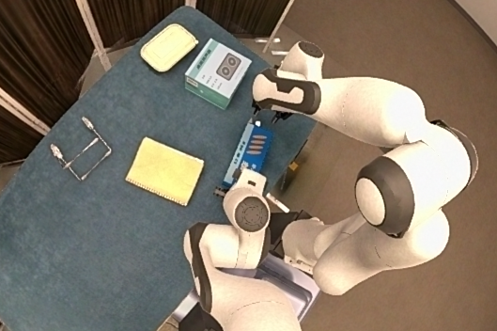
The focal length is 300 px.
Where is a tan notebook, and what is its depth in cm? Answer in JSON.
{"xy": [158, 161], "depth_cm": 90.8}
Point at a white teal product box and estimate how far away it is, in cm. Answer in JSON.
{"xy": [213, 67], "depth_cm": 98.3}
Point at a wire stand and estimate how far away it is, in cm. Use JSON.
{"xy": [88, 124], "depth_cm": 85.8}
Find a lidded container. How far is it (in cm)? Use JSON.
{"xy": [163, 43], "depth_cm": 99.6}
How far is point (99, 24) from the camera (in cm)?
129.8
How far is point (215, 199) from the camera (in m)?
0.93
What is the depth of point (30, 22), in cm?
73.5
